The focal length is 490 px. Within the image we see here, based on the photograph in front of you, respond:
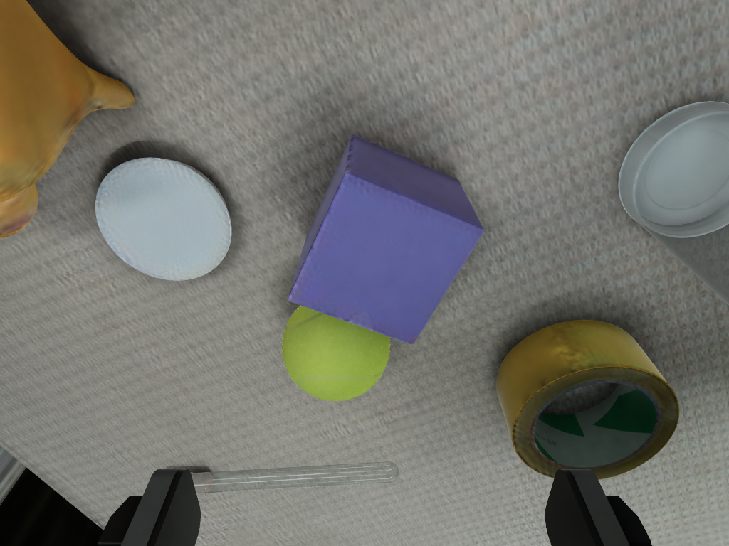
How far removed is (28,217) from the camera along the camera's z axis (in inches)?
9.92

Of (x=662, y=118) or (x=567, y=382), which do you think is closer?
(x=662, y=118)

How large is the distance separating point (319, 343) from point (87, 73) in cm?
17.8

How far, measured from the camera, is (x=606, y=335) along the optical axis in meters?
0.311

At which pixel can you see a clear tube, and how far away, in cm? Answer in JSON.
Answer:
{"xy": [331, 475], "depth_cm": 39.0}

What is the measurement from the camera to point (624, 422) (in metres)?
0.338

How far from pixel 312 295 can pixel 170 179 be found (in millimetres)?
107

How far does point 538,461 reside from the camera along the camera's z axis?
32.7 cm

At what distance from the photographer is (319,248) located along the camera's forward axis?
22.3 cm

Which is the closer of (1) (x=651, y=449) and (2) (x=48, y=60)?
(2) (x=48, y=60)

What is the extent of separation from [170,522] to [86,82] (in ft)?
0.714

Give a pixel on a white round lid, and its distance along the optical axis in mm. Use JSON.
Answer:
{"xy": [169, 228], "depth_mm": 282}

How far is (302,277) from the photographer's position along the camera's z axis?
23.2cm

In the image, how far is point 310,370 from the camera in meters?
0.273

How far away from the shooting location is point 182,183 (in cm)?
26.8

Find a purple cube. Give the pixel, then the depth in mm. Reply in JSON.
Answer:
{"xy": [413, 215], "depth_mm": 213}

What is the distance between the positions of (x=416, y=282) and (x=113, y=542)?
6.34 inches

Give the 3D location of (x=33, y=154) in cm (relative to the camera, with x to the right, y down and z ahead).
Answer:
(-13.8, -4.9, 20.3)

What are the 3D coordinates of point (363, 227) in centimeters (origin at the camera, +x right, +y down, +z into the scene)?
(0.0, -2.0, 21.7)

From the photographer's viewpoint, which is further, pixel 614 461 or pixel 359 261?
pixel 614 461
